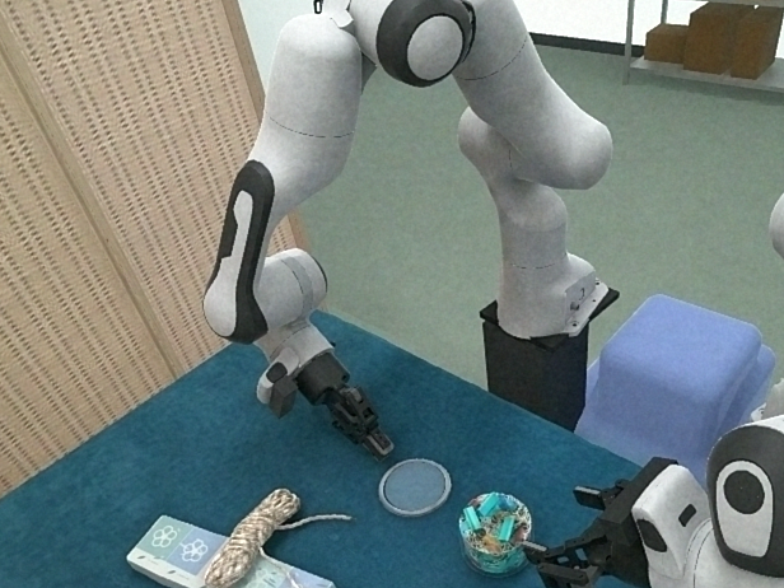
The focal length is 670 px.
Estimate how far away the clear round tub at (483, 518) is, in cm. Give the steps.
True size: about 11.5 cm
Opposite edges: (490, 485), (503, 576)
Size in the image = sqrt((503 - 490)^2 + (576 - 485)^2) = 92 px
Depth = focal length * true size / size in the image = 670 * 11.5 / 92 = 83.8 cm
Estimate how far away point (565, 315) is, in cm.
117.8
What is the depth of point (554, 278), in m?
1.13
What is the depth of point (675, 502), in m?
0.57
